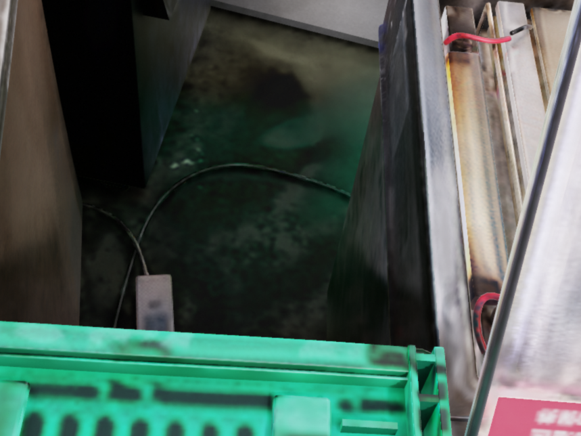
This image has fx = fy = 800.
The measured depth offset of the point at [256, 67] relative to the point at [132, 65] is 46.4 centimeters.
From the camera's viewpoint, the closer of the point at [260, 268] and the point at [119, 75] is the point at [119, 75].
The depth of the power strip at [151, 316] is 110.0 centimeters.
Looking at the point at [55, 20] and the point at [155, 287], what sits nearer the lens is the point at [55, 20].
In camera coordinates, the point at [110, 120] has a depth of 108.7 centimeters.
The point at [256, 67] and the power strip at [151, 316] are 56.4 centimeters apart.
